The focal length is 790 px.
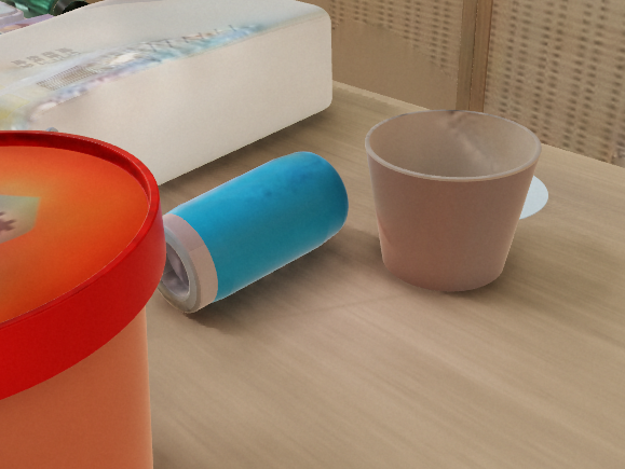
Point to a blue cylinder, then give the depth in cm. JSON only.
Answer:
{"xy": [285, 198], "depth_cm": 35.7}

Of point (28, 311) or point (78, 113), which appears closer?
point (28, 311)

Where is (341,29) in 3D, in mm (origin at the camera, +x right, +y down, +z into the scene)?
(57, -410, 1576)

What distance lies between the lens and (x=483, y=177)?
0.325 m

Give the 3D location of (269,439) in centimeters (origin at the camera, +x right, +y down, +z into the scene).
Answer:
(-1.6, 7.4, 28.5)

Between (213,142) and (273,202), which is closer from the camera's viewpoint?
(273,202)

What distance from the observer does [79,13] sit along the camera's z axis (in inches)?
20.83

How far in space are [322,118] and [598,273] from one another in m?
0.235

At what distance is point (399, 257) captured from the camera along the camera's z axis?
0.364 metres

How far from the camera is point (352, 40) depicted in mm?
1566

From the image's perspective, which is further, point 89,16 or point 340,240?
point 89,16

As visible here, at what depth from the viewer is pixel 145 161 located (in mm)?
438

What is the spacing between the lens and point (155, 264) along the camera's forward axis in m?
0.193

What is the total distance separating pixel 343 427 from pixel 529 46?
1.112 meters

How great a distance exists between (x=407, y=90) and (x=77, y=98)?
1.179m

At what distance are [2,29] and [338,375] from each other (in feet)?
1.459

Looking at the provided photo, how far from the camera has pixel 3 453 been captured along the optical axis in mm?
176

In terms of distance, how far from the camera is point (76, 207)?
205 millimetres
